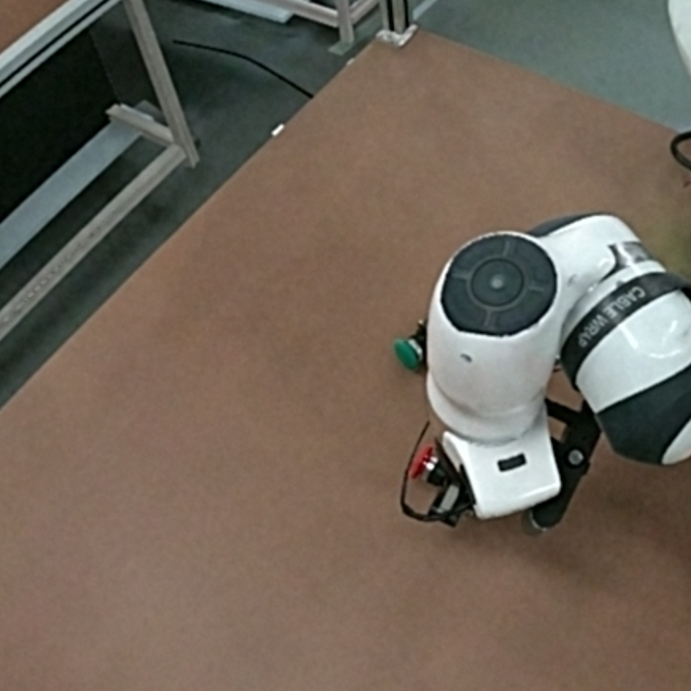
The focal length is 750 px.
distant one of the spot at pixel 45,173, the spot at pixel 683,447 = spot at pixel 45,173
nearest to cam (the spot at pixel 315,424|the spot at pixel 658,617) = spot at pixel 658,617
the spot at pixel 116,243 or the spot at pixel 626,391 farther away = spot at pixel 116,243
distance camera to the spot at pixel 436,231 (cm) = 95.1
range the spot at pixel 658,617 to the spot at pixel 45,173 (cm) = 182.9
